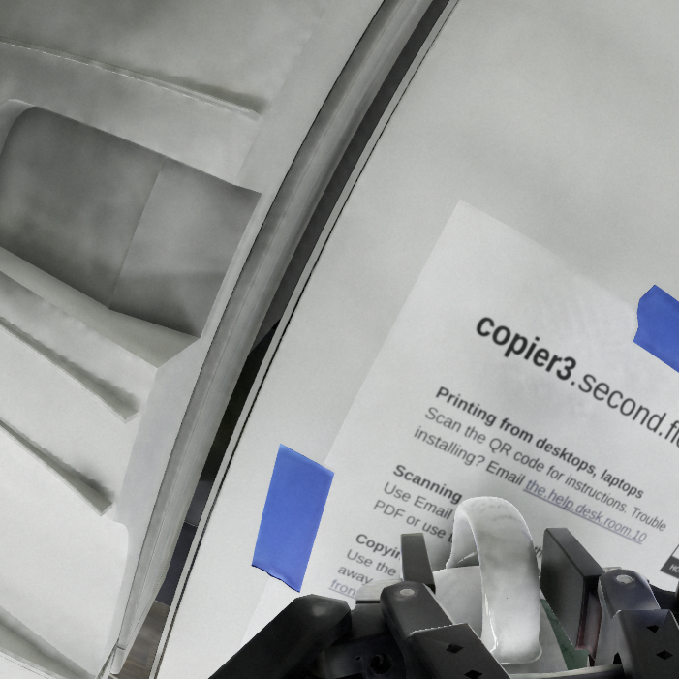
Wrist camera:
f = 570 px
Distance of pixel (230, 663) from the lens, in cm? 8.9 centimetres.
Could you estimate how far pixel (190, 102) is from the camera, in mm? 130 millimetres.
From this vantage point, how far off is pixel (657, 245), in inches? 7.5 inches.
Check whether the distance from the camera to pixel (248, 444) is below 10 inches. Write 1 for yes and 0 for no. 1
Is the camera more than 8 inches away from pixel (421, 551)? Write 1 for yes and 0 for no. 0
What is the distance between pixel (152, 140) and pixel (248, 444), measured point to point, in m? 0.125 metres.
